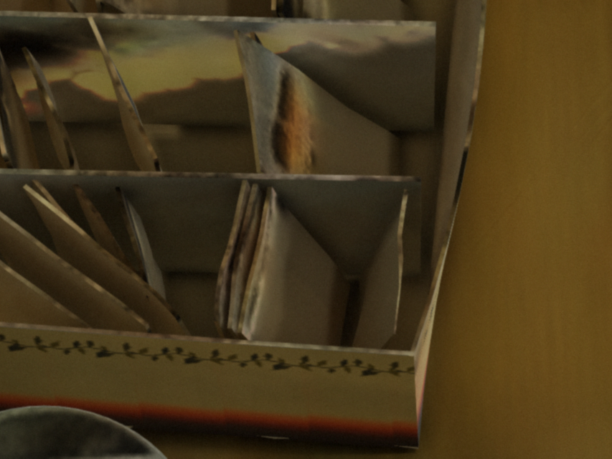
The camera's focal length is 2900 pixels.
Please tell me the depth of the surface at 118,122 as seen from the camera. (in millimetres) -> about 766 mm
How far are the surface at 245,213 and the surface at 587,295 from each other? (in millimetres) -> about 106 mm
How far is the surface at 125,55 from me, looking through this camera? (in millimetres) -> about 727 mm
Tell me the distance from the camera to the surface at 426,145. (in millimetres) -> about 762 mm
